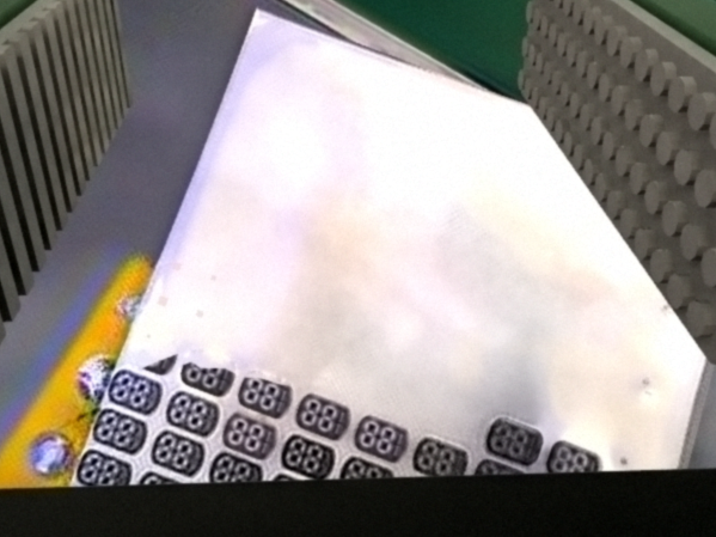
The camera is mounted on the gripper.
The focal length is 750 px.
the surface at (x=173, y=102) depth value: 29.4 centimetres.
distance camera to the surface at (x=702, y=342): 6.7 centimetres.
the surface at (x=165, y=127) depth (from camera): 29.2 centimetres.
dist the surface at (x=165, y=127) to the surface at (x=313, y=113): 5.9 centimetres.
